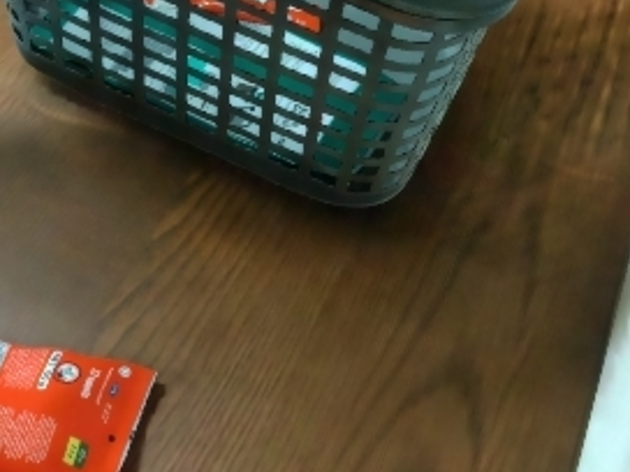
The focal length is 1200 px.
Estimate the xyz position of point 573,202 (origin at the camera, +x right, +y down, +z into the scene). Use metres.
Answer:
(0.219, -0.028, 1.011)

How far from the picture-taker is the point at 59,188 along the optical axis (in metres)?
0.942

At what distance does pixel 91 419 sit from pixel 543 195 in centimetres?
42.3

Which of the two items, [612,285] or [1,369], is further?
[612,285]

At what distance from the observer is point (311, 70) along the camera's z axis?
3.284 feet

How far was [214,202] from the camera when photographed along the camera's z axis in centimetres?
95.6

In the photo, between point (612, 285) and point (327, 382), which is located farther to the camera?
point (612, 285)

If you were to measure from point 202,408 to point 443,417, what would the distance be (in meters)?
0.171

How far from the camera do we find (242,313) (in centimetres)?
89.8

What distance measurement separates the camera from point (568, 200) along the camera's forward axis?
1012 millimetres

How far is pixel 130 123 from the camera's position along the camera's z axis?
99.2 centimetres

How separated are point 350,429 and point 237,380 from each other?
0.087 metres

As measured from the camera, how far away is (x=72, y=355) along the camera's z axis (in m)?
0.838

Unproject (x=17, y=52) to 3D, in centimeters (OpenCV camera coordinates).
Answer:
(-25.3, -15.7, 102.1)

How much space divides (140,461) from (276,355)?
0.125m

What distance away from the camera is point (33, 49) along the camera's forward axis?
988 millimetres
